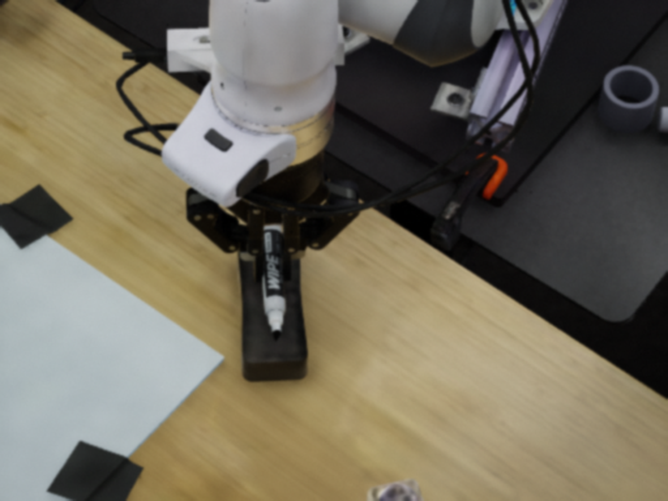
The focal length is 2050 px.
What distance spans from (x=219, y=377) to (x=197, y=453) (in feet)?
0.234

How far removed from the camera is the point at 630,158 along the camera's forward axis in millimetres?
1841

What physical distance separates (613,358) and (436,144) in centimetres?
81.0

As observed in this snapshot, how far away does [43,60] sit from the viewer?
1.823 m

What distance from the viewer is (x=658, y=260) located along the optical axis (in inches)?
70.01

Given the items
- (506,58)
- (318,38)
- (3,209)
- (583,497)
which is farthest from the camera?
(506,58)

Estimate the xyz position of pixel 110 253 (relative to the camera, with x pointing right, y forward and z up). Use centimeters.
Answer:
(-18.5, 170.1, -0.3)

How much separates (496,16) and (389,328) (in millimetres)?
342

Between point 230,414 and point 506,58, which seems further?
point 506,58

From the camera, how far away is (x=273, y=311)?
1593mm

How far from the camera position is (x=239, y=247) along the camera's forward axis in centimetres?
157.9

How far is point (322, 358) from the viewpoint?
5.403 feet

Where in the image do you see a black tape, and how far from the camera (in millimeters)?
(84, 466), 1575 millimeters

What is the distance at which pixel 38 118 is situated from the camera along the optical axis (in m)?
1.784

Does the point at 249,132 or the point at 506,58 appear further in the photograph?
the point at 506,58

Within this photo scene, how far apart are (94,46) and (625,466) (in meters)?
0.612

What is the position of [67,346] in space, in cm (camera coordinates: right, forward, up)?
(-21.3, 164.1, -7.7)

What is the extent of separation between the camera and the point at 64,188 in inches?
68.47
